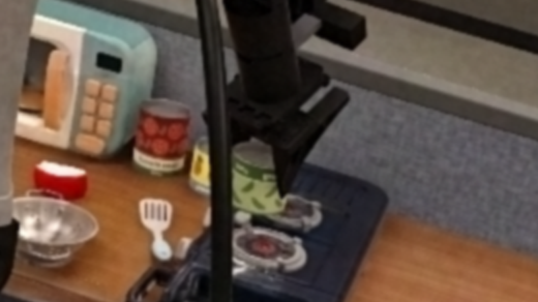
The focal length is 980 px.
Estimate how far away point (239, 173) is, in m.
0.974
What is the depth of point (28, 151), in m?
1.161
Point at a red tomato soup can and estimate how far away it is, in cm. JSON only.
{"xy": [167, 142], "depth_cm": 116.6}
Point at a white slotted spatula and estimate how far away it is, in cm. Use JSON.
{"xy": [153, 227], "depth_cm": 106.5}
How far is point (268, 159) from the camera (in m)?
1.004
